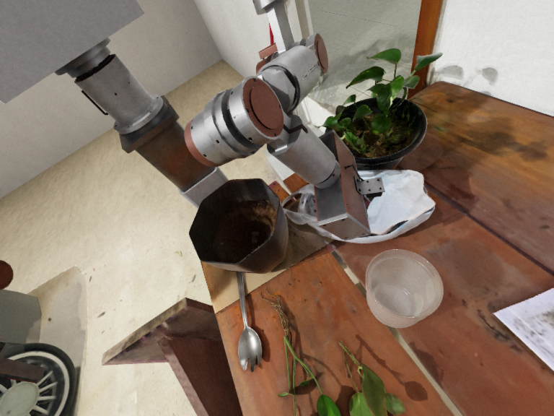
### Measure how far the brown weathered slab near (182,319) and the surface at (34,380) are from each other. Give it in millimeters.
236 mm

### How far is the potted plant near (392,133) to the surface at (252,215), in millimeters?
361 mm

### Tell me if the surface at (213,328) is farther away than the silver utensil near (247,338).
yes

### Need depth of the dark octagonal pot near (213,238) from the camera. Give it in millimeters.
469 mm

